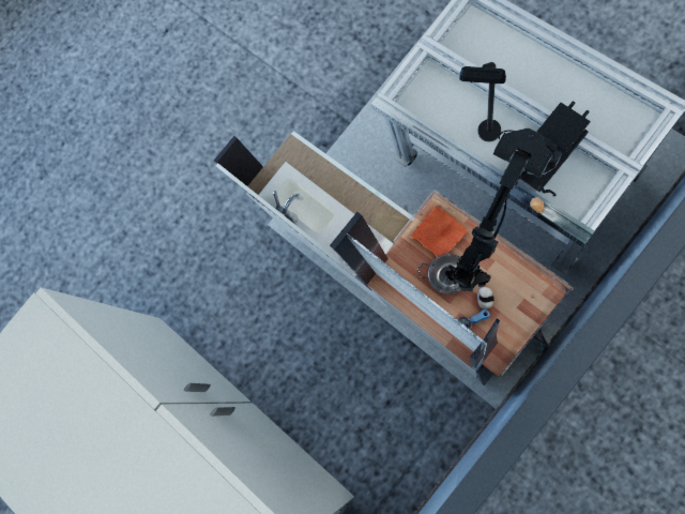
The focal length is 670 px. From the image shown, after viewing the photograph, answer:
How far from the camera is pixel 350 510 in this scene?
83.99 inches

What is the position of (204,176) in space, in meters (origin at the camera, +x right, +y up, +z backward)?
(-0.506, 0.298, -2.473)

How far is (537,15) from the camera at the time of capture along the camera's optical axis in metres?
2.354

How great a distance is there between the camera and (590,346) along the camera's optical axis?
1.287m

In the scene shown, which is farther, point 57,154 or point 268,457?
point 57,154

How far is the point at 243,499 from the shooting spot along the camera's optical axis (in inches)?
58.62

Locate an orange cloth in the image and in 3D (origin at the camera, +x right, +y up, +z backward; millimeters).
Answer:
(441, 224), at (248, 82, -1680)

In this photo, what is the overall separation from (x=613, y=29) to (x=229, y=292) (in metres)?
1.603

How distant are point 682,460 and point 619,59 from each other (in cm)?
130.2

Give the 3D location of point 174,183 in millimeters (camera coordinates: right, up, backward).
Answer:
(-621, 272, -2490)

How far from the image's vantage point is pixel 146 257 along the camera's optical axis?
8.040ft

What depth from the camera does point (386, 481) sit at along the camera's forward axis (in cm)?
213.0

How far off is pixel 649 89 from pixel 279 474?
1356mm

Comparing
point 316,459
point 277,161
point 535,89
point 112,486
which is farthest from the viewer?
point 316,459

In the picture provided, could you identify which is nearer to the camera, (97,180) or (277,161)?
(277,161)

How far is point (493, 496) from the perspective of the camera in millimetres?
2062

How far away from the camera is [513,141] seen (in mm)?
1297

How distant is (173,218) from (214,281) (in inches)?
11.40
